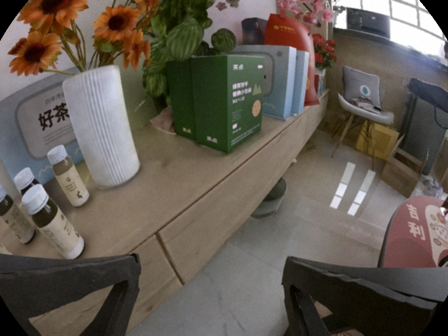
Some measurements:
<question>Sideways and up-down adjustment to point the claw at the green box at (x=234, y=98) (millimetres)?</question>
<answer>26 mm right, 154 mm up</answer>
<question>I want to point straight at the point at (x=107, y=24). In my camera view, up or down?</question>
<answer>Up</answer>
<question>would 20 mm of forward travel leave the gripper short of the small bottle at (x=44, y=211)</question>
<answer>Yes</answer>
<question>Test item: indicate whether the small bottle at (x=44, y=211) is located left or right of the gripper.</question>
<answer>Left</answer>
<question>How far does the camera sit from the wooden furniture at (x=238, y=200) (millimetres)?</question>
<answer>417 mm</answer>
<question>to point at the white vase at (x=106, y=136) how must the gripper move in left right and up down
I need it in millimetres.</question>
<answer>175 mm left, 81 mm up</answer>
